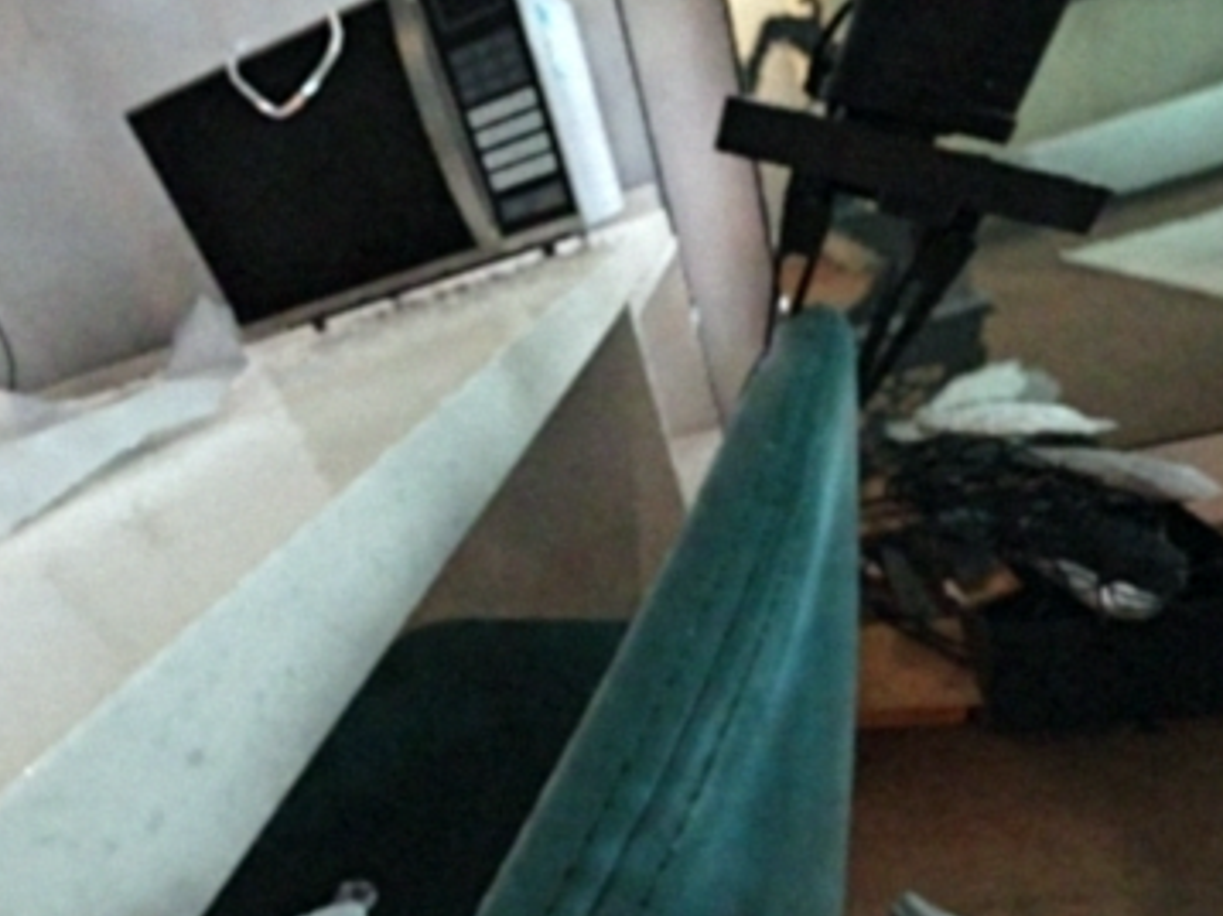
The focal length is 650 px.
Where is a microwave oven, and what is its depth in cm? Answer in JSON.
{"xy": [452, 176], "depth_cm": 70.7}
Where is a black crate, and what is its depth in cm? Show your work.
Location: (1081, 661)
Opposite edges: (1076, 414), (1076, 728)
Size in pixels = 728 - 414 = 314 px
Real size: about 47.7 cm
Depth = focal length * real size / size in pixels = 650 * 47.7 / 314 = 98.7 cm
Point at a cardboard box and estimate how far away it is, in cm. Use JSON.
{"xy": [907, 668], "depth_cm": 94.9}
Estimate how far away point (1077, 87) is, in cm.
91.9
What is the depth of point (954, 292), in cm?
106.6
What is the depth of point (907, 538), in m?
1.136
